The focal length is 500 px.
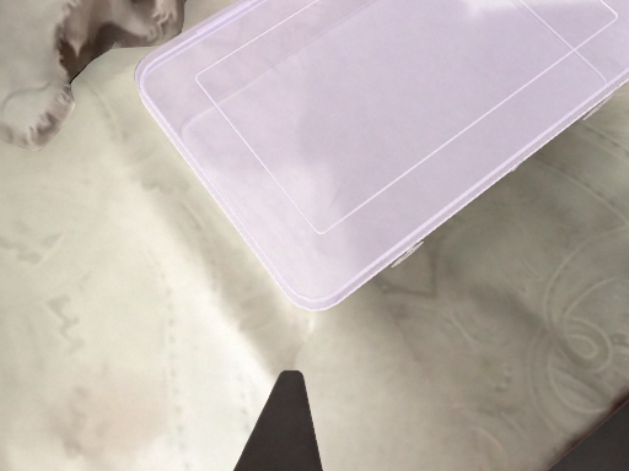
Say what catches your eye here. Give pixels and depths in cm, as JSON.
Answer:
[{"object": "translucent plastic box", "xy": [328, 82], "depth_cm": 15.9}]

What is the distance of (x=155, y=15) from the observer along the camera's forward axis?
204 millimetres

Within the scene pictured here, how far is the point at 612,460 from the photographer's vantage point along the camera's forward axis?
0.372 metres

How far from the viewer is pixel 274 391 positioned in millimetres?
108

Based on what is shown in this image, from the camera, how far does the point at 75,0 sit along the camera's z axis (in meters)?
0.181

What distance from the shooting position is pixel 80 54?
0.202m
